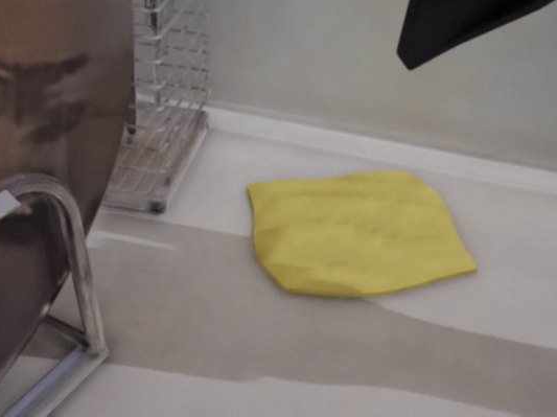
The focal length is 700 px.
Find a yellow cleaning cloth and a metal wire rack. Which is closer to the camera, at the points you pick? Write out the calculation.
Yellow cleaning cloth: pixel (405, 241), depth: about 54.2 cm
Metal wire rack: pixel (157, 137), depth: about 62.8 cm
Comparison: 54.2 < 62.8
Closer: yellow cleaning cloth
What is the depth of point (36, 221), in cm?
37.5
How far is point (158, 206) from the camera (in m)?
0.560
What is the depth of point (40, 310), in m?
0.403
